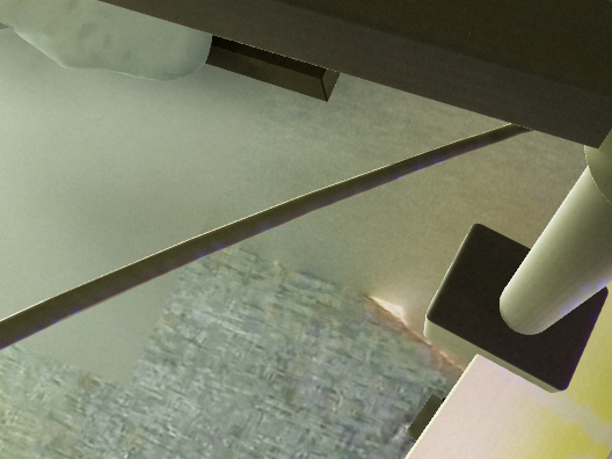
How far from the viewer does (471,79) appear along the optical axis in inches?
4.81

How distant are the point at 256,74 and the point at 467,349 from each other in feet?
3.546

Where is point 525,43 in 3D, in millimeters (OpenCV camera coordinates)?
(40, -34, 112)

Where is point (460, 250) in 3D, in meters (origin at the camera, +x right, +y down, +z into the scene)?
(0.083, 0.012, 0.341)

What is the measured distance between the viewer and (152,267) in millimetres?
106

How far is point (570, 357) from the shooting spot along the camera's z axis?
316 mm

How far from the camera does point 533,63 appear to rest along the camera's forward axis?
0.111 meters

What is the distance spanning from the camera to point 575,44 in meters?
0.110

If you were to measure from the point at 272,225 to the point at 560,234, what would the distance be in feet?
0.358

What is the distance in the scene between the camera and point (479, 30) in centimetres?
11.4

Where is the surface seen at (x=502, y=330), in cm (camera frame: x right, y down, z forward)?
(10.1, 5.2, 32.5)

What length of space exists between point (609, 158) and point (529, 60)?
2.9cm

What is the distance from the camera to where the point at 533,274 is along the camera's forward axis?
23.6 centimetres

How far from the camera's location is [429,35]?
116 millimetres

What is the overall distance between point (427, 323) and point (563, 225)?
6.93 inches

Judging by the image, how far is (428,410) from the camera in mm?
1116

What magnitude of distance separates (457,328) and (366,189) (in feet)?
0.703

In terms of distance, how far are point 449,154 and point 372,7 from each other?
0.045 m
